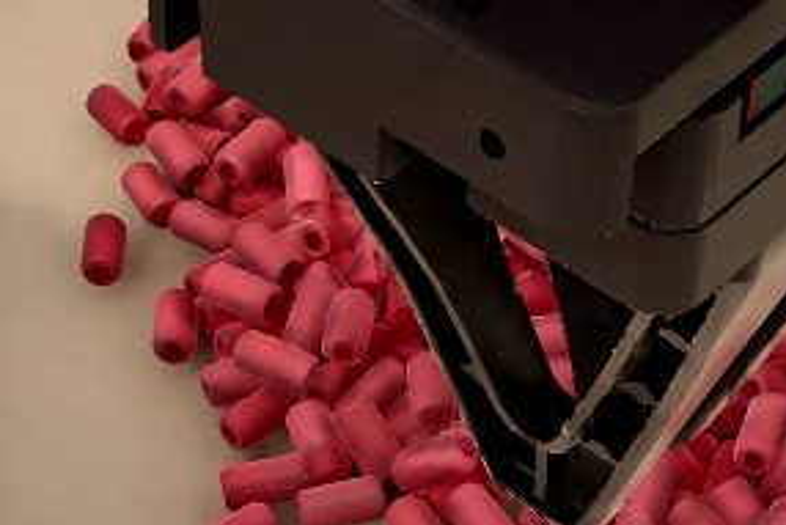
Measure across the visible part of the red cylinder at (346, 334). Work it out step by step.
True size ≈ 1.0 cm
Endpoints: (340, 365), (357, 289)
Size in the image = sqrt((357 - 340)^2 + (365 - 289)^2) = 78 px
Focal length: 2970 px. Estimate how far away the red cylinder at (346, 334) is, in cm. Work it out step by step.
Distance = focal length * true size / size in the image = 2970 * 1.0 / 78 = 38.1 cm
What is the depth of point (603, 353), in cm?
31.3
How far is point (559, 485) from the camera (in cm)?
31.0
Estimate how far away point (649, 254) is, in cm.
22.4
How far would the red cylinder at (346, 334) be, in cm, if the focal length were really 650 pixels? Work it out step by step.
Distance = focal length * true size / size in the image = 650 * 1.0 / 78 = 8.3 cm
